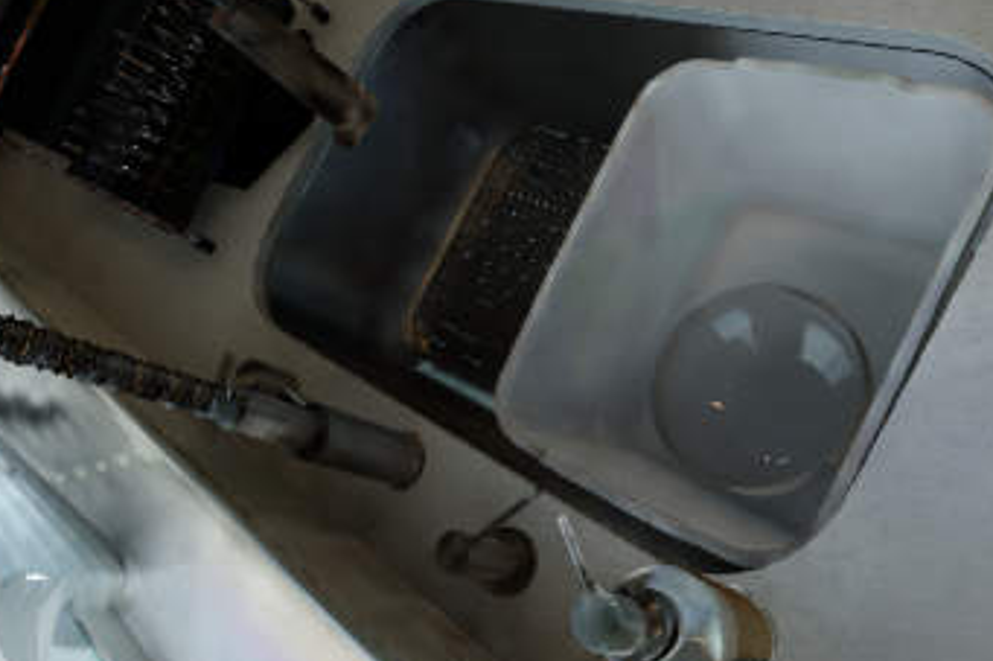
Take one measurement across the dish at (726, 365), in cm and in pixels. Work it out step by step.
Physical size ≈ 19.2 cm
Edge pixels: (712, 485), (809, 291)
Size in pixels = sqrt((809 - 712)^2 + (485 - 291)^2) = 217 px
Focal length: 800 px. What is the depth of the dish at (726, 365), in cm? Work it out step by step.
Distance from the camera = focal length * physical size / size in pixels = 800 * 19.2 / 217 = 70.8 cm
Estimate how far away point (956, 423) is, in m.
0.460
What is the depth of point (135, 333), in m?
0.993
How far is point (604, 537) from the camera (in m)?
0.562
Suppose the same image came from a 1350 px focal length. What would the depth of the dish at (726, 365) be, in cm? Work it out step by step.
Distance from the camera = focal length * physical size / size in pixels = 1350 * 19.2 / 217 = 119.4 cm
